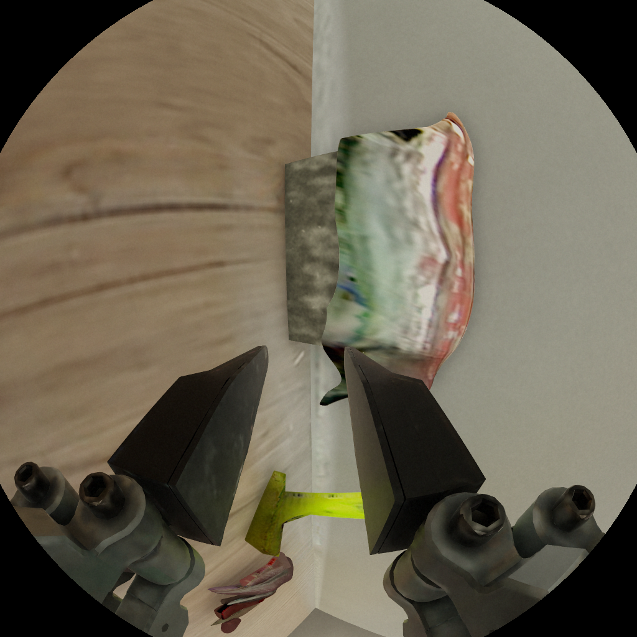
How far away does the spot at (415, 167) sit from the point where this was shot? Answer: 9.2 centimetres.
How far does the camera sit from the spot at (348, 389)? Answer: 6.8 centimetres.
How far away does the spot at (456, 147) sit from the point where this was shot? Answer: 8.2 centimetres.
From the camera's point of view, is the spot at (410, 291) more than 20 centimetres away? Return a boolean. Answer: False
